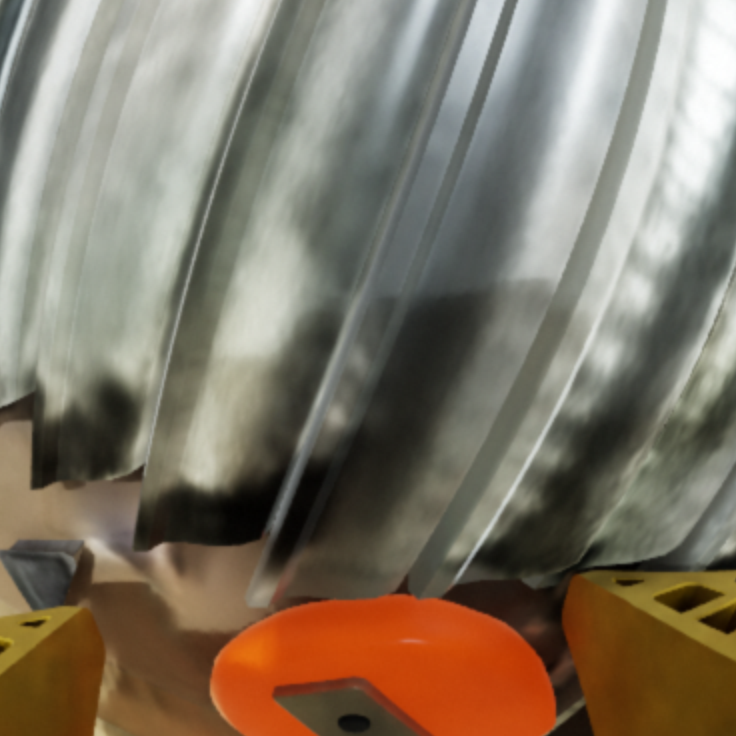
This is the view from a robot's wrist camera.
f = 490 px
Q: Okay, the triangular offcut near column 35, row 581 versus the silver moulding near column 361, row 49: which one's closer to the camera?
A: silver moulding
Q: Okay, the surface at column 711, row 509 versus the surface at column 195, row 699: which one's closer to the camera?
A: surface at column 711, row 509
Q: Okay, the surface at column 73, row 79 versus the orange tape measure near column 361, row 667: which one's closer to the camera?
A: surface at column 73, row 79
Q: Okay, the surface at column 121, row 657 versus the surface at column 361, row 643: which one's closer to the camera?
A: surface at column 361, row 643
